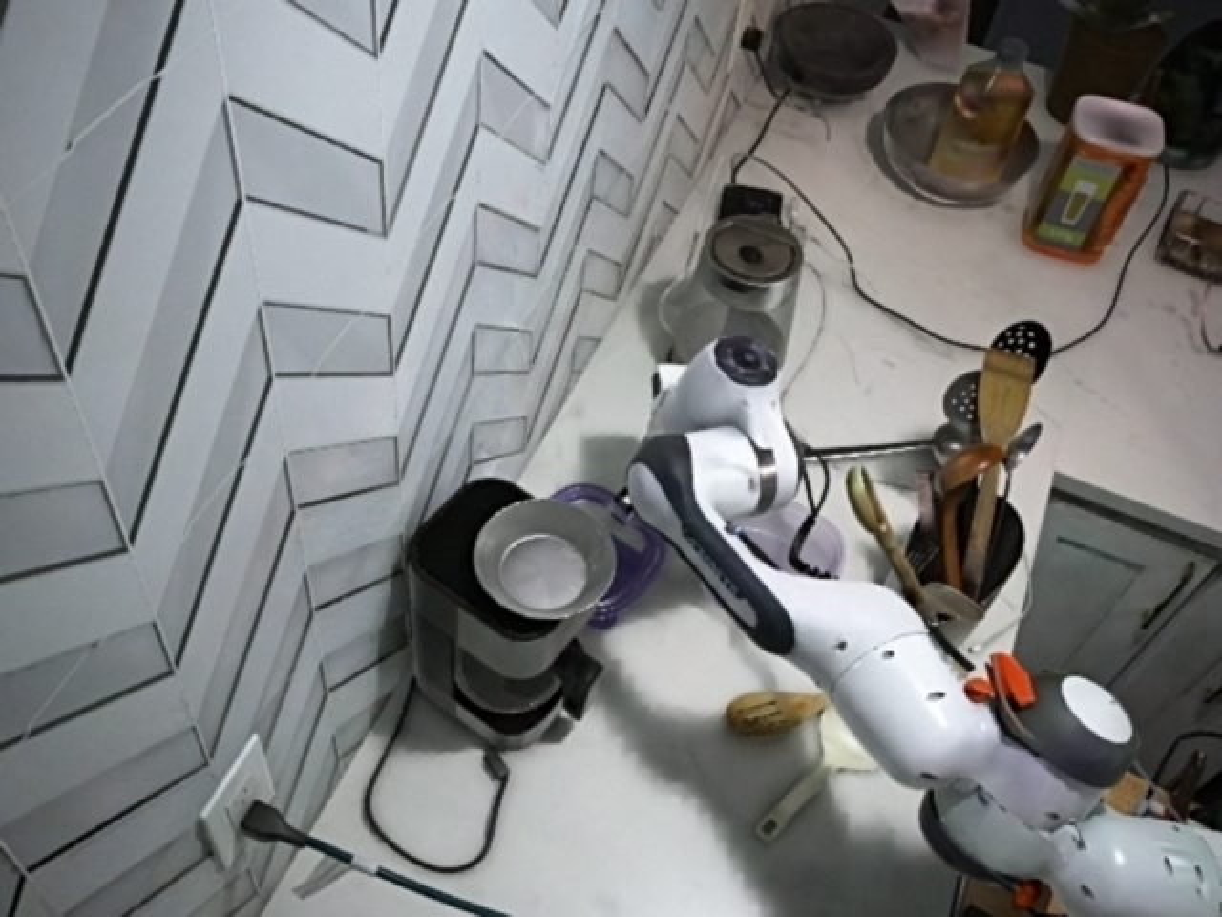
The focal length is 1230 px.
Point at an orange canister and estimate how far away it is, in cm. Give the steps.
Pixel: (1079, 201)
Edges: (1057, 257), (1130, 103)
Apparent span = sqrt((1130 - 1057)^2 + (257 - 103)^2) = 170 px
True span: about 24.4 cm
Distance = focal length * true span / apparent span = 1230 * 24.4 / 170 = 176.5 cm
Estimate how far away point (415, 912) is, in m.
1.214
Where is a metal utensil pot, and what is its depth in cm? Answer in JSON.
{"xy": [1016, 539], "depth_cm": 140.3}
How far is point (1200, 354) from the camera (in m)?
1.818
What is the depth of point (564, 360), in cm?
154.3
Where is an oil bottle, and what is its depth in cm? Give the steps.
Pixel: (980, 153)
Edges: (954, 95), (1023, 123)
Apparent span = sqrt((1023 - 954)^2 + (123 - 95)^2) = 74 px
True span: about 11.2 cm
Distance = focal length * true span / apparent span = 1230 * 11.2 / 74 = 186.2 cm
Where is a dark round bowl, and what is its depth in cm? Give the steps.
Pixel: (850, 41)
Edges: (775, 56), (896, 56)
Apparent span = 896 - 775 = 121 px
True span: about 20.1 cm
Distance = focal length * true span / apparent span = 1230 * 20.1 / 121 = 204.3 cm
